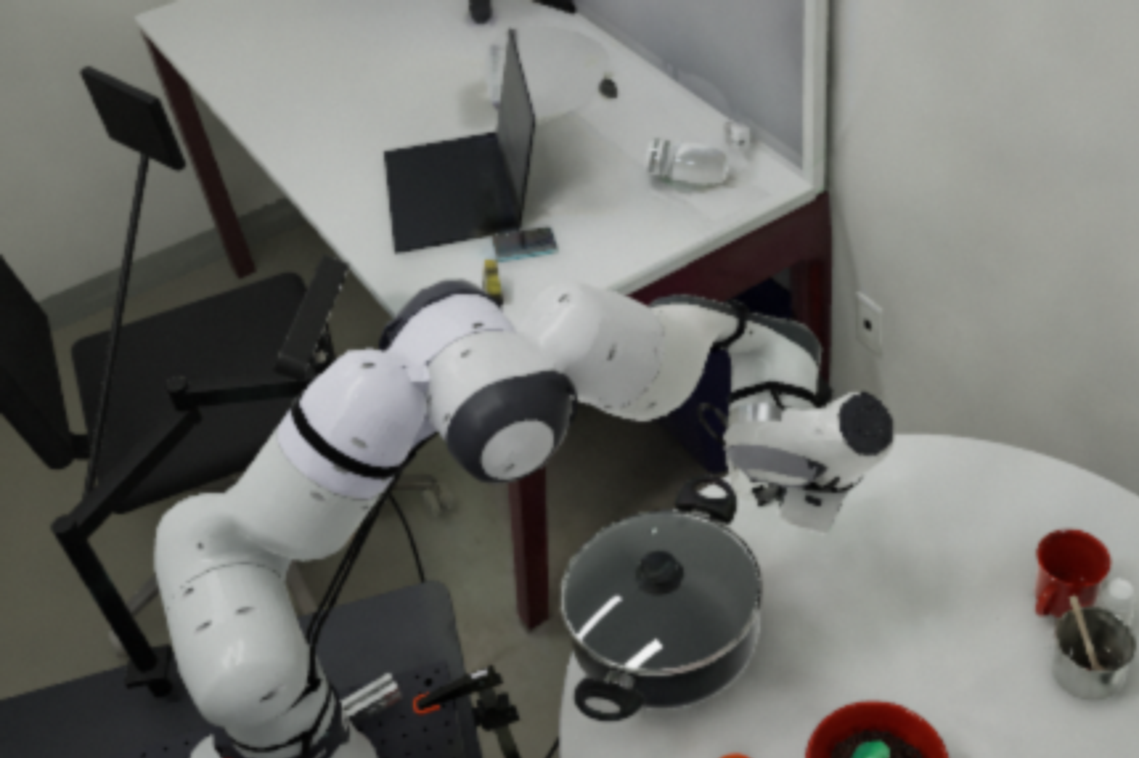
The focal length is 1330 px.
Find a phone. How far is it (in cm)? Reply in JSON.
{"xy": [525, 242], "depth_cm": 232.5}
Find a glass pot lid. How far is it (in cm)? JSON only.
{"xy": [642, 563], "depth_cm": 160.5}
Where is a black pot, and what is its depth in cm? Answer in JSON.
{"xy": [599, 679], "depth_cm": 160.9}
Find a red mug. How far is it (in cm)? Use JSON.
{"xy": [1084, 571], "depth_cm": 172.7}
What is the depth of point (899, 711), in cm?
155.5
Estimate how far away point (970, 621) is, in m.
1.703
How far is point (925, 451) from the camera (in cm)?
191.7
